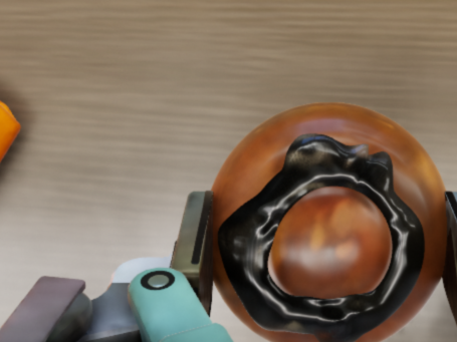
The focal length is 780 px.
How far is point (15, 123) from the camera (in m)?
0.271
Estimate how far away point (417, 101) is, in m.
0.273
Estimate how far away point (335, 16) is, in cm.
27.1
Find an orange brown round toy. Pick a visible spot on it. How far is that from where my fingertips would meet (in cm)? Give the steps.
Where the fingertips would meet: pixel (325, 217), depth ≈ 20.5 cm
Orange brown round toy: pixel (345, 202), depth ≈ 18.4 cm
Ahead = object depth − fingertip depth = 18.4 − 20.5 = -2.1 cm
Right of the fingertips ≈ 0.3 cm
Down from the fingertips ≈ -0.7 cm
Total distance = √(ahead² + right² + down²) = √((-2.1)² + 0.3² + (-0.7)²) = 2.2 cm
